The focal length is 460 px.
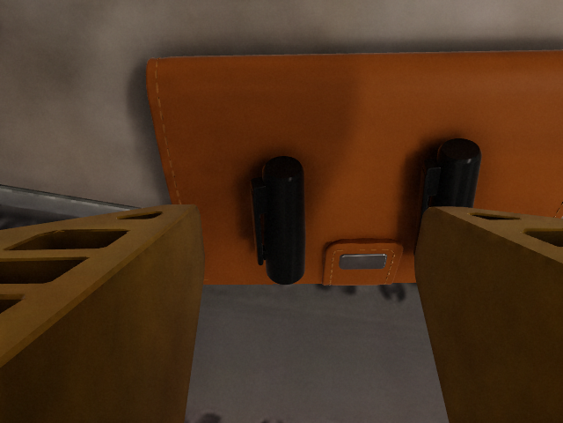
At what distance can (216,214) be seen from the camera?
0.410 ft

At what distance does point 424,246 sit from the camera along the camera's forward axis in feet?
0.258

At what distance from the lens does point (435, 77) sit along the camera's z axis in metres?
0.101

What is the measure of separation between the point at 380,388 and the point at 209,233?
0.110 m

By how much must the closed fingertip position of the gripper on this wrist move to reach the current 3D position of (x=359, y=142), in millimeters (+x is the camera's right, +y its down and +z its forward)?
(13, -21, 26)

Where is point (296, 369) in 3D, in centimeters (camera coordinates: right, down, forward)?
(0.6, 6.5, 19.0)

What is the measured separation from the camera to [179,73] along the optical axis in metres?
0.101

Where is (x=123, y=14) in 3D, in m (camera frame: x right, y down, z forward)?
(-0.035, -0.044, 0.103)

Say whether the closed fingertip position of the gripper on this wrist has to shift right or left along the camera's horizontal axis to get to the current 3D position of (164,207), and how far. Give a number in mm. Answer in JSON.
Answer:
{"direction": "left", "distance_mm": 23}

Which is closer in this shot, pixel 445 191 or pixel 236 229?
pixel 445 191

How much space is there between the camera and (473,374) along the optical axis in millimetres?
60

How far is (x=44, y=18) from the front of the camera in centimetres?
10.4

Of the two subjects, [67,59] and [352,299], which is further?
[352,299]

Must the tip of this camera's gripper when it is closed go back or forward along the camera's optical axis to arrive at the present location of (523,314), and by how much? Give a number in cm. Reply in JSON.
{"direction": "back", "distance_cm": 3.5}

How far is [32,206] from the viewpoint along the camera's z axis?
213mm

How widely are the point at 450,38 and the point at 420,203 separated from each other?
3.9 cm

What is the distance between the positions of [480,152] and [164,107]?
0.233 feet

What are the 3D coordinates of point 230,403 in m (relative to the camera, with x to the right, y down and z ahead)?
(-0.019, 0.072, 0.174)

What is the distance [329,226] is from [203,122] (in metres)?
0.046

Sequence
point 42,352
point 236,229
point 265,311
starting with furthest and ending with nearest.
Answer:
1. point 265,311
2. point 236,229
3. point 42,352

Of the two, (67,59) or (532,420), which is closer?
(532,420)

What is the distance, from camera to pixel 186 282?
0.226 ft

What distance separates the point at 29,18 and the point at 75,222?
0.223ft

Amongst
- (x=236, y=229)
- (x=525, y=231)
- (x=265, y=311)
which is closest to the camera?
(x=525, y=231)

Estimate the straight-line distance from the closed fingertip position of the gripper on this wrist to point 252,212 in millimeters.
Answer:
33

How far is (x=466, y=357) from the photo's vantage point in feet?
0.204
